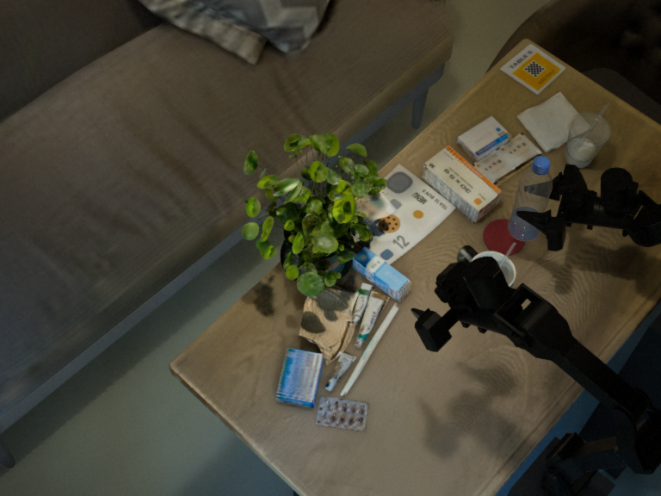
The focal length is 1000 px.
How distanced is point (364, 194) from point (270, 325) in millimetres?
336

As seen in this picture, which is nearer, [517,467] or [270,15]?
[517,467]

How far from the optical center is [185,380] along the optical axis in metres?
1.973

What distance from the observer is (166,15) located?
2.632 metres

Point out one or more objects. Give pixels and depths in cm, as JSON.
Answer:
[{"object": "green potted plant", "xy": [328, 231], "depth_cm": 189.7}, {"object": "white carton", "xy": [446, 172], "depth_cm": 216.6}, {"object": "long white strip", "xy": [383, 325], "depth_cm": 203.0}, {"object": "yellow card", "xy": [534, 75], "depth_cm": 237.0}, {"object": "white box", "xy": [482, 145], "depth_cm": 223.9}, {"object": "clear water bottle", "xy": [532, 195], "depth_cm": 193.3}]

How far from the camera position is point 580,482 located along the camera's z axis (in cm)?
178.3

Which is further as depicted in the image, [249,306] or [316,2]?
[316,2]

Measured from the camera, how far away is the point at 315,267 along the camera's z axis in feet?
6.392

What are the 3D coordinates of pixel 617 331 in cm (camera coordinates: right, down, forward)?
(58.3, 16.9, 203.8)

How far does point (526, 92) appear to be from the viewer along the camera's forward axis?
7.699 feet

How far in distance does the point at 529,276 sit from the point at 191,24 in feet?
3.779

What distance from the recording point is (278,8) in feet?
8.576

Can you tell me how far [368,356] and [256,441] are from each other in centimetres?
28.0

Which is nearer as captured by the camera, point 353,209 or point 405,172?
point 353,209

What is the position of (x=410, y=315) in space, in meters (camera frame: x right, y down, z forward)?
(0.163, 0.138, 2.050)

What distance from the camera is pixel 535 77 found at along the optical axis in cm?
236.8

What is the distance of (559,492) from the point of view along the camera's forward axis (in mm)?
1780

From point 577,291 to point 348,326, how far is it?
0.486 meters
